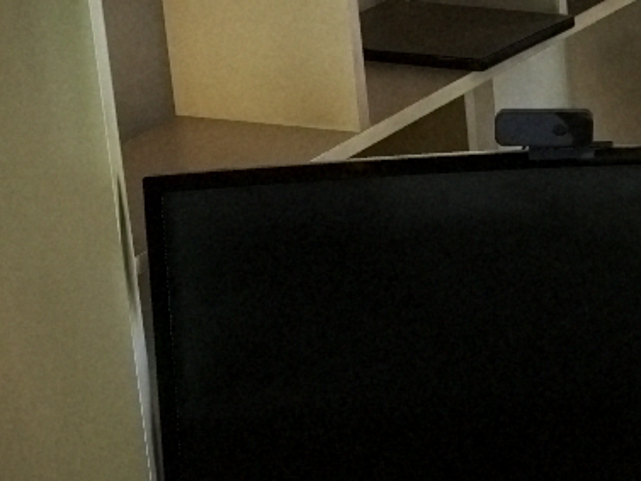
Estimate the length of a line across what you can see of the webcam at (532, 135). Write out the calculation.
Real span ≈ 8.8 cm
Opposite edges: (494, 135), (592, 135)
Span in pixels = 592 - 494 = 98 px
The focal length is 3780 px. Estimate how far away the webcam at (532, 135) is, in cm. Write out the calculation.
Depth = focal length × real span / span in pixels = 3780 × 8.8 / 98 = 339.4 cm
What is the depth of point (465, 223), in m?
3.42
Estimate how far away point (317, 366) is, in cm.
345.0
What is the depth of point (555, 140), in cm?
339.1
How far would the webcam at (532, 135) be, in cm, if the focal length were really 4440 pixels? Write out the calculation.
Depth = focal length × real span / span in pixels = 4440 × 8.8 / 98 = 398.7 cm
